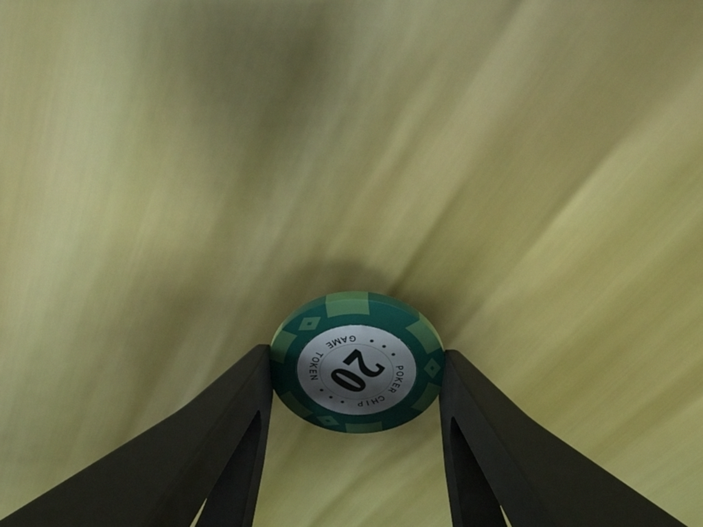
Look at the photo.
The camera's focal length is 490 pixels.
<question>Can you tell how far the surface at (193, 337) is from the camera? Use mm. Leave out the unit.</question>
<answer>146</answer>
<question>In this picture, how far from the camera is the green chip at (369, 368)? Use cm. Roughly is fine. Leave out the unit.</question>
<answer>11</answer>
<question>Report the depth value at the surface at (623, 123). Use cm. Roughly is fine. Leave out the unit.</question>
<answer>11</answer>
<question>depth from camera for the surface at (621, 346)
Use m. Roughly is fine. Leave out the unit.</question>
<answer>0.14</answer>
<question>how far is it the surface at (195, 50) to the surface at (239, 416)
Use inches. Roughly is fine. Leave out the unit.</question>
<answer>3</answer>
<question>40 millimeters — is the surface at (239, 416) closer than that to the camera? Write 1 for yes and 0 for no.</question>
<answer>0</answer>
